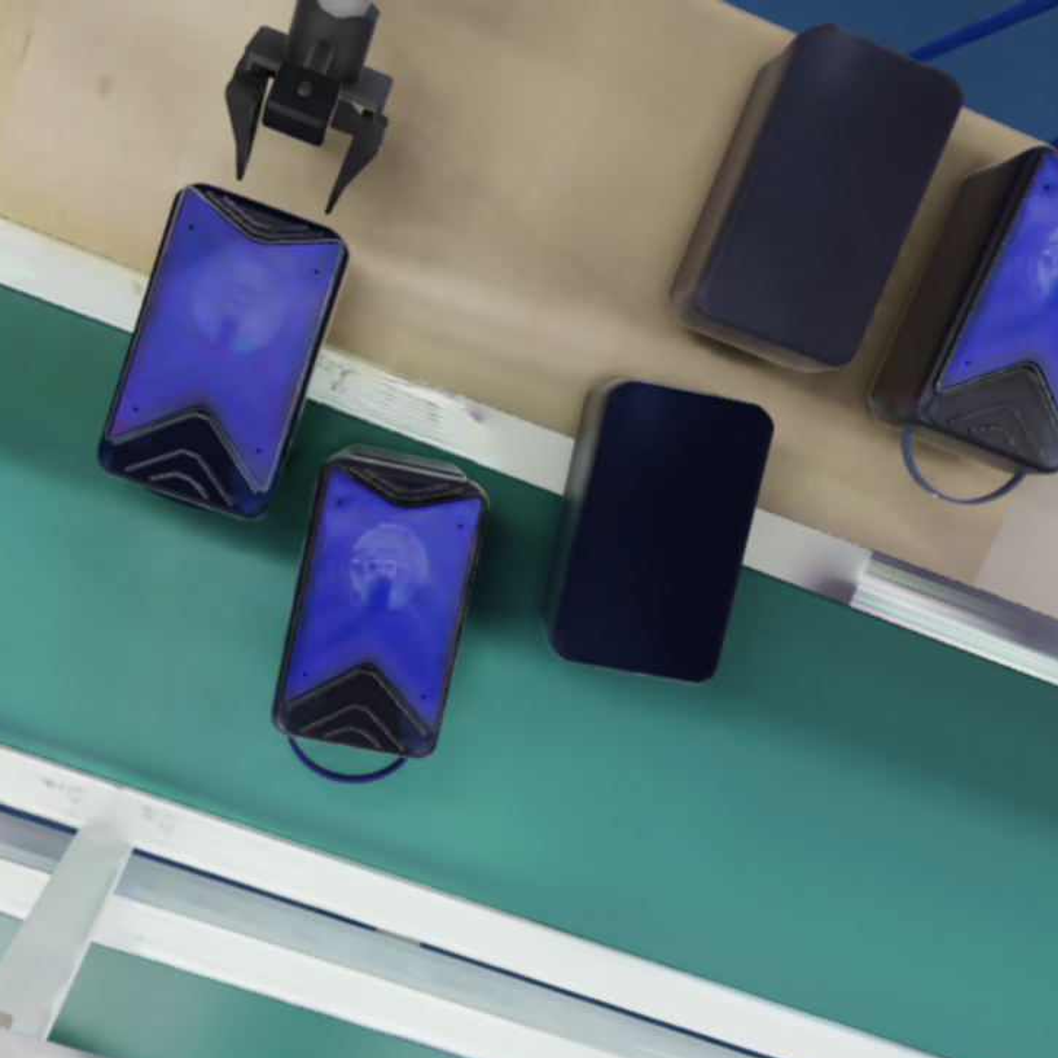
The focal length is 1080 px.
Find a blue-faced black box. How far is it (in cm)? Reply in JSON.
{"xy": [233, 375], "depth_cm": 81.8}
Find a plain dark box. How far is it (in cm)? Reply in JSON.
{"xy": [806, 274], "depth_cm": 83.1}
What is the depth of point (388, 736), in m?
0.876
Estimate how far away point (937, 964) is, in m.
1.051
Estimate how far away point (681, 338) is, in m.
0.936
